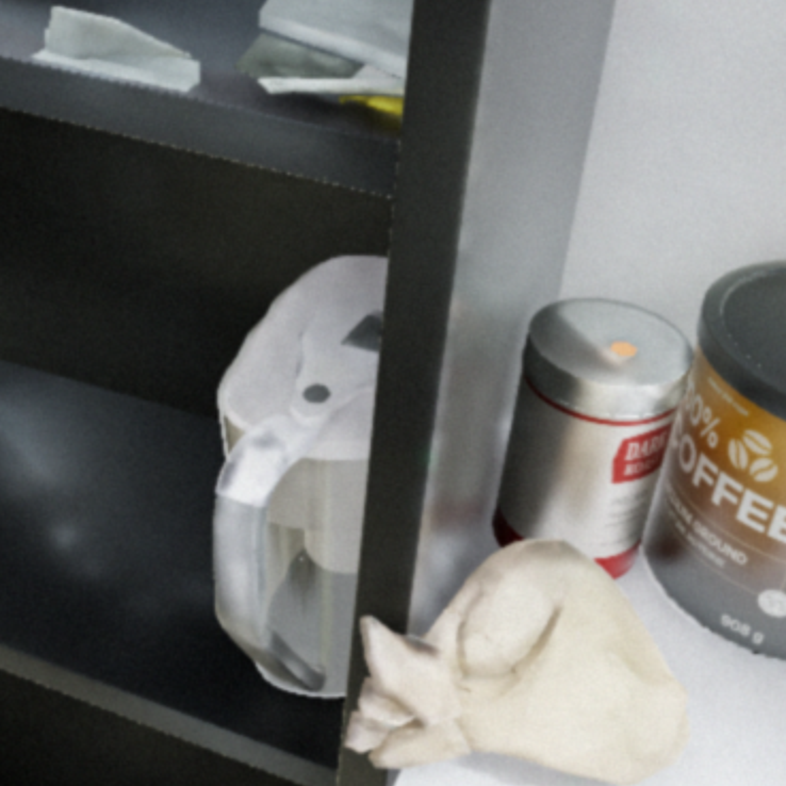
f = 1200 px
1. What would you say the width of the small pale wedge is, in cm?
Something like 2.4 cm.
